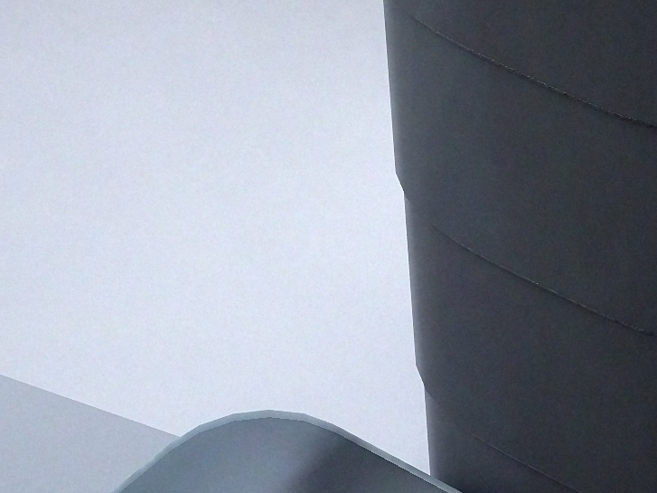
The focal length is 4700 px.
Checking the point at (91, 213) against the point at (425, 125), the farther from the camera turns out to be the point at (91, 213).
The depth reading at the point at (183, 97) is 92.5 centimetres.
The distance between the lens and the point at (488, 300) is 69.9 centimetres.
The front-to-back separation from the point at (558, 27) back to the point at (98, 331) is 22.7 centimetres.
